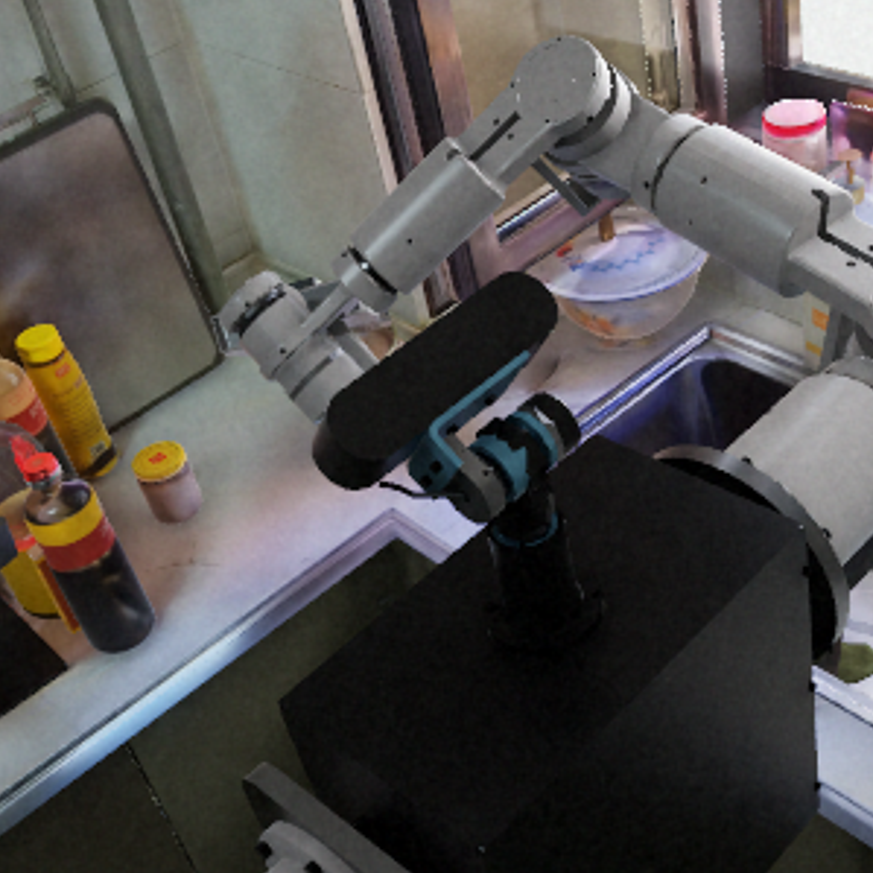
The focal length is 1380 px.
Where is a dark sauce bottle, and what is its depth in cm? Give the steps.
Position in the image: (103, 602)
Opposite edges: (54, 577), (122, 543)
Size in pixels = sqrt((122 - 54)^2 + (577 - 543)^2) = 76 px
True size: about 8.0 cm
Distance = focal length * true size / size in pixels = 1380 * 8.0 / 76 = 145.3 cm
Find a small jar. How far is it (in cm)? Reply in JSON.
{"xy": [185, 503], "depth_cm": 172.8}
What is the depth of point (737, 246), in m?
1.072
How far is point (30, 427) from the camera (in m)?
1.696
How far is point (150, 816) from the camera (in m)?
1.640
